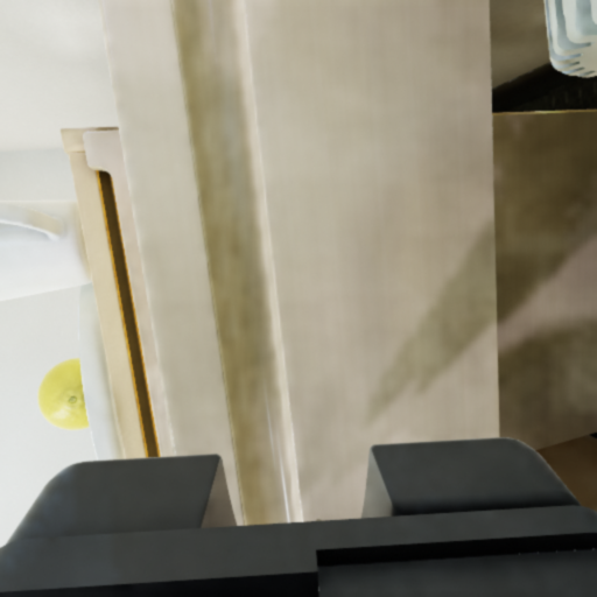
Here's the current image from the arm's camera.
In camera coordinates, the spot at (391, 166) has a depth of 156 mm.
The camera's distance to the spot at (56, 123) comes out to 672 mm.
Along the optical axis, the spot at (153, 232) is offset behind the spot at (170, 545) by 97 mm.
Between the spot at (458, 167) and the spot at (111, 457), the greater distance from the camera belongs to the spot at (111, 457).
